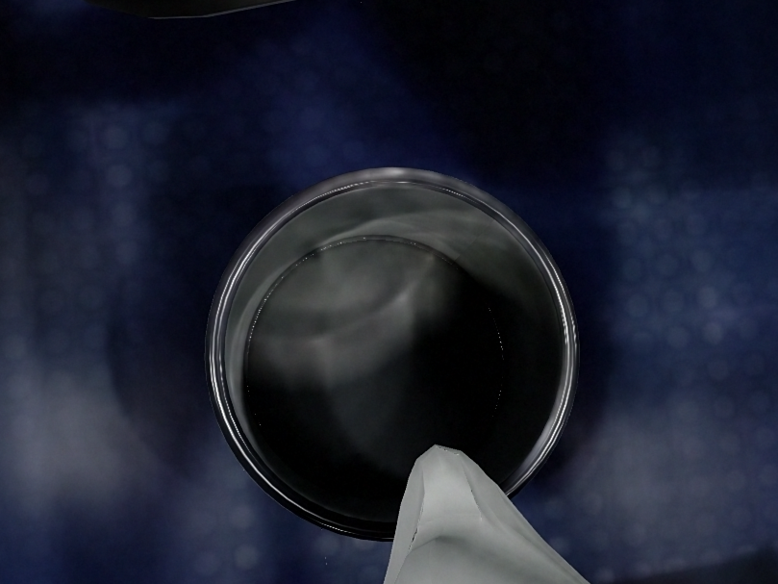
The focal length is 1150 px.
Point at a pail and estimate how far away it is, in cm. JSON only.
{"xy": [405, 331], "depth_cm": 98.7}
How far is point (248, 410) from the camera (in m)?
0.93
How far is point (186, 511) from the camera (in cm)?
95.2
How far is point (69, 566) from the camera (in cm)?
93.5
